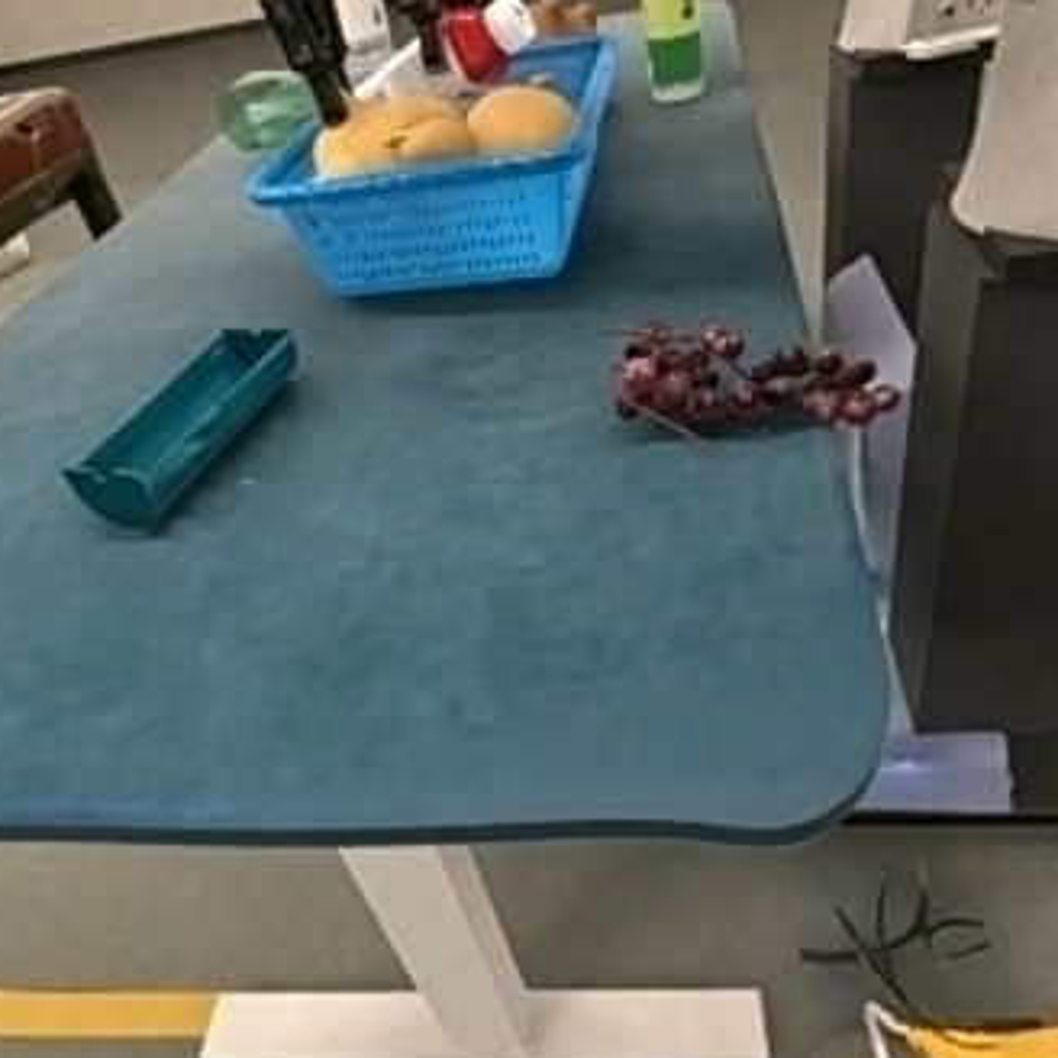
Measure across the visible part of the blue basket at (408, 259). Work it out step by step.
Physical span ≈ 26.0 cm
Edge pixels: (245, 185), (593, 153)
Span in the image = sqrt((593 - 245)^2 + (185 - 153)^2) = 349 px
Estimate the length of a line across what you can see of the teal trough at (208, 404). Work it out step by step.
Physical span ≈ 17.7 cm
Edge pixels: (92, 509), (289, 332)
Span in the image = sqrt((289 - 92)^2 + (509 - 332)^2) = 265 px
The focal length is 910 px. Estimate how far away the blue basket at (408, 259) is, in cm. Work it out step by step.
Distance = focal length * physical span / span in the image = 910 * 26.0 / 349 = 67.8 cm
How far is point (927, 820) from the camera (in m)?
1.029
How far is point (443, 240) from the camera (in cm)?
69.4
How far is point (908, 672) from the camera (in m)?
0.935
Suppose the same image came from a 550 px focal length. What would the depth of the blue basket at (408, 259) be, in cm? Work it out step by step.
Distance = focal length * physical span / span in the image = 550 * 26.0 / 349 = 41.0 cm
